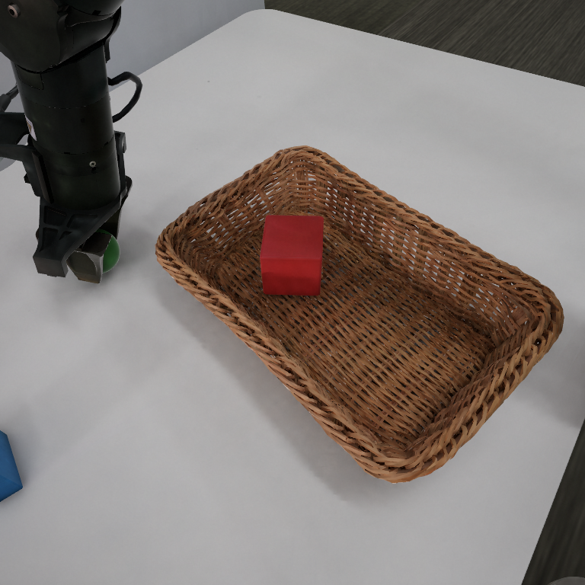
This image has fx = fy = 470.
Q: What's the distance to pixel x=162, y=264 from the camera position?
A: 384 millimetres
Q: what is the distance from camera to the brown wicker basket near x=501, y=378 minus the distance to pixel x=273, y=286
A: -100 millimetres
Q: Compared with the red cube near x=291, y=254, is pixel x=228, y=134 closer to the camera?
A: no
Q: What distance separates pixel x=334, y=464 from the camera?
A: 336 millimetres
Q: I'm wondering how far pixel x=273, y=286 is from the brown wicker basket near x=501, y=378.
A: 189 millimetres
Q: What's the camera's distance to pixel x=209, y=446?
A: 350 millimetres
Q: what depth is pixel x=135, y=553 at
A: 308 millimetres
